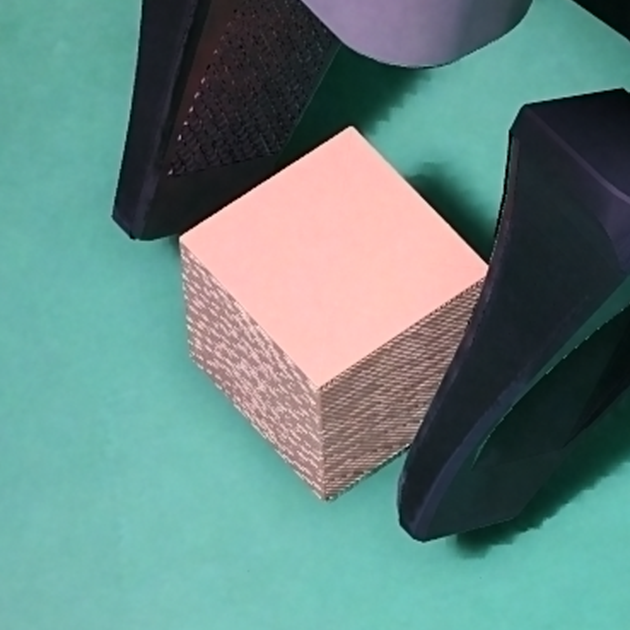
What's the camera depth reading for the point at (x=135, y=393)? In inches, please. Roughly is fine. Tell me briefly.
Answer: The distance between the lens and the point at (x=135, y=393) is 24 inches.
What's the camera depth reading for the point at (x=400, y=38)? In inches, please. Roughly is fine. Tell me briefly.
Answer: The distance between the lens and the point at (x=400, y=38) is 18 inches.
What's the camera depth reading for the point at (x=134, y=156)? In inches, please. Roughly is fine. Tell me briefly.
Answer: The distance between the lens and the point at (x=134, y=156) is 23 inches.
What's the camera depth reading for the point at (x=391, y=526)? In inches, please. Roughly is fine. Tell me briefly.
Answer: The distance between the lens and the point at (x=391, y=526) is 23 inches.
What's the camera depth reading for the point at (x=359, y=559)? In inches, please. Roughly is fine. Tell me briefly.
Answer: The distance between the lens and the point at (x=359, y=559) is 23 inches.
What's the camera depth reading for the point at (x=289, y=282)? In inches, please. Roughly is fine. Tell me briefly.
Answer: The distance between the lens and the point at (x=289, y=282) is 23 inches.
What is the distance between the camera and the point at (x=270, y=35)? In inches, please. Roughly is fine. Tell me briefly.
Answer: The distance between the lens and the point at (x=270, y=35) is 23 inches.
